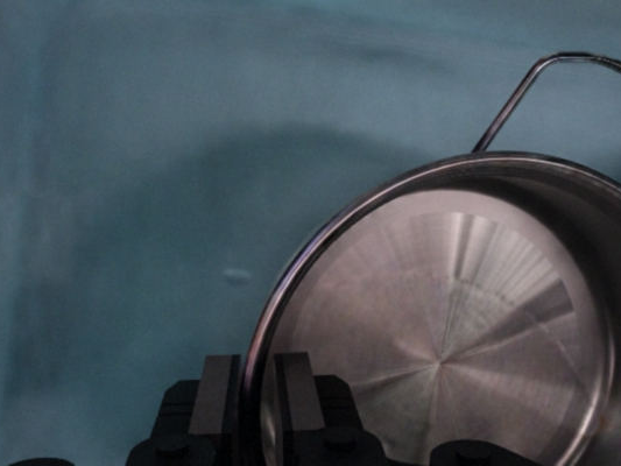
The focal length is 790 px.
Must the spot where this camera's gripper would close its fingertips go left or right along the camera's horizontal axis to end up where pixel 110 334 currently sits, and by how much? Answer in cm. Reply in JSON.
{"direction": "left", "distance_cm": 3.9}

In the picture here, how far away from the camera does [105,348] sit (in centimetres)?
19.4

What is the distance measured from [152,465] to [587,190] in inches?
3.80

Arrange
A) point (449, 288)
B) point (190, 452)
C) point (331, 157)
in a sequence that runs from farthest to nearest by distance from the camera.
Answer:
point (331, 157)
point (449, 288)
point (190, 452)

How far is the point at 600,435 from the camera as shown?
186 mm

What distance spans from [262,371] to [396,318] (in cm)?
4.1

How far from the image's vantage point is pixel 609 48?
0.602ft

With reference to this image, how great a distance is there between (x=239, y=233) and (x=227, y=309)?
0.063ft

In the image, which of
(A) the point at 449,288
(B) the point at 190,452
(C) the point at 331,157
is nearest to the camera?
(B) the point at 190,452

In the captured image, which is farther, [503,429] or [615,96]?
[615,96]

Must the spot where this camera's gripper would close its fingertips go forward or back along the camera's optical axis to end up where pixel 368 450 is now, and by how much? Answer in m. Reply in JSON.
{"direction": "back", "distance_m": 0.040}

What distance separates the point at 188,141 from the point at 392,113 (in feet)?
0.17

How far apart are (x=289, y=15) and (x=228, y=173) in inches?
1.58

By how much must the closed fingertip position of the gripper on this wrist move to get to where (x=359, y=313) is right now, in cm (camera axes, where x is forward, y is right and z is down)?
(2.3, 2.1, -1.7)

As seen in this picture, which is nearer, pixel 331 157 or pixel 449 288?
pixel 449 288

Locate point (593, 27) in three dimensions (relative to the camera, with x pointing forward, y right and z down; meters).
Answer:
(0.167, 0.060, -0.044)

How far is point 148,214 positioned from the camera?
192 mm

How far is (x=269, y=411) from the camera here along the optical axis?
173mm

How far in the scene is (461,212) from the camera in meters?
0.18

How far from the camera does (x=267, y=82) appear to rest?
19.2cm

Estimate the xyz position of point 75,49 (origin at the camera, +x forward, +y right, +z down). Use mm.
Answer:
(182, -54, -42)

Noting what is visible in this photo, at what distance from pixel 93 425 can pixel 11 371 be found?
2.6 centimetres

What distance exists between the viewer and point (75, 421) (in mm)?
195

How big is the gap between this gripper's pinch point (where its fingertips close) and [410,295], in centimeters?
4.5

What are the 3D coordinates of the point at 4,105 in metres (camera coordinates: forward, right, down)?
(0.151, -0.058, -0.024)

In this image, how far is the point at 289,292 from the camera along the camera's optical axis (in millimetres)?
139
